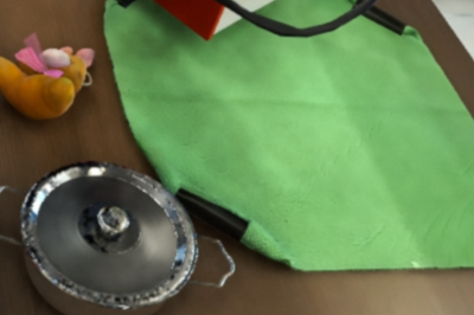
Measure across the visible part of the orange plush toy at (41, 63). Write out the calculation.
Actual size ≈ 5.2 cm
Endpoints: (25, 39), (70, 104)
Size in pixels = √((70 − 25)² + (104 − 39)²) = 79 px
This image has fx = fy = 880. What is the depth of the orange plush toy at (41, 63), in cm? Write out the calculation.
Distance from the camera = focal length × actual size ÷ size in pixels = 880 × 5.2 ÷ 79 = 57.9 cm
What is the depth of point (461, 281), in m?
0.579
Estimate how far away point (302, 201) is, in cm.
58.8
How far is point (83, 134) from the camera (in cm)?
58.0
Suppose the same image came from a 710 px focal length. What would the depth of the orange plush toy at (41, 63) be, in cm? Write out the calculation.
Distance from the camera = focal length × actual size ÷ size in pixels = 710 × 5.2 ÷ 79 = 46.7 cm
